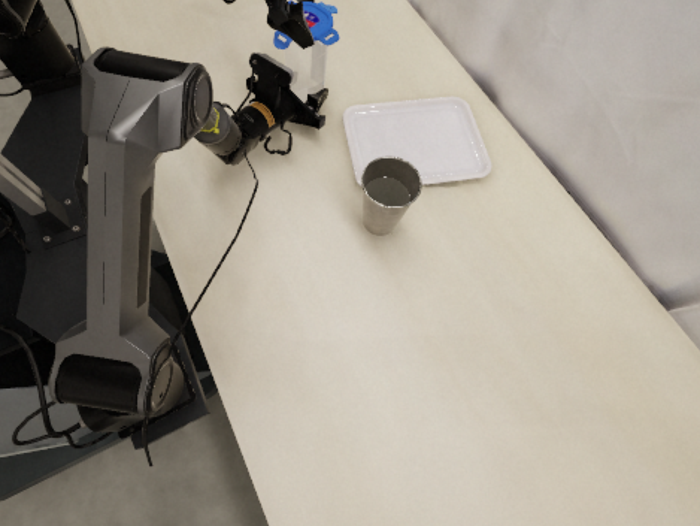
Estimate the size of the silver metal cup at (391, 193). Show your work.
Actual size: about 12.1 cm
Endpoints: (391, 157), (391, 231)
Size in pixels = 231 - 157 = 74 px
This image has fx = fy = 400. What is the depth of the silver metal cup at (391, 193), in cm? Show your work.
Depth = focal length * actual size / size in pixels = 400 * 12.1 / 74 = 65.4 cm
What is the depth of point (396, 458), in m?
0.54
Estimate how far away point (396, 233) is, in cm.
68.4
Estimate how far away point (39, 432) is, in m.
0.84
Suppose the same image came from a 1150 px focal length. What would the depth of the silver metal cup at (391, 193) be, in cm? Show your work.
Depth = focal length * actual size / size in pixels = 1150 * 12.1 / 74 = 188.0 cm
